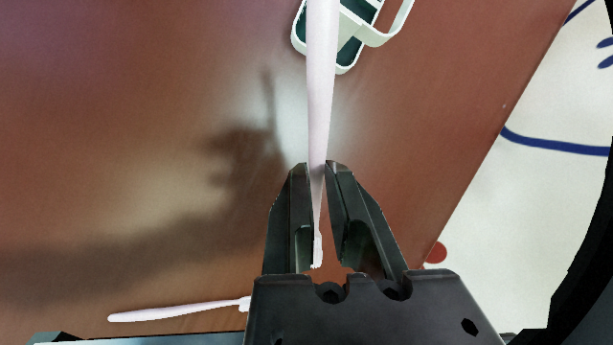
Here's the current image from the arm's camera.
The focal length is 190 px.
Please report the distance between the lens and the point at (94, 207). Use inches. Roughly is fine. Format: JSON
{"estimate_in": 8}
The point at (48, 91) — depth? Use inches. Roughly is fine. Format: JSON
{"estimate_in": 7}
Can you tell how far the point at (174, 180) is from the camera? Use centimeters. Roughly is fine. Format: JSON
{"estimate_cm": 22}
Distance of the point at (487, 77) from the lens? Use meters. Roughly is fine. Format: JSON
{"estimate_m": 0.27}
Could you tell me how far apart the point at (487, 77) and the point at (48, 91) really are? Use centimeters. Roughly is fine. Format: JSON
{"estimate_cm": 53}
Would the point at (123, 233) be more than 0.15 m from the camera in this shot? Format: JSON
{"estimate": true}
